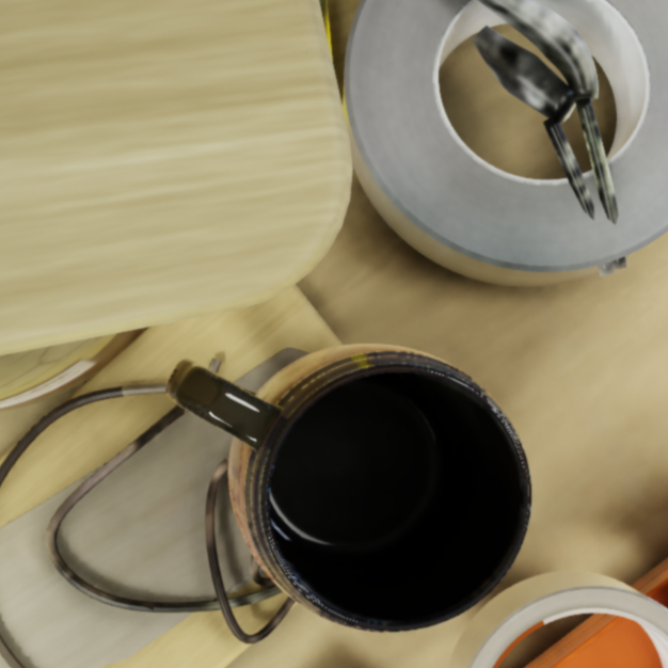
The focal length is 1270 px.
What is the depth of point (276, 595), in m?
0.495
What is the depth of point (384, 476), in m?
0.486
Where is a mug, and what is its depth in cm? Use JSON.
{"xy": [363, 466], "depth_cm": 48.3}
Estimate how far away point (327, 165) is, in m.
0.221
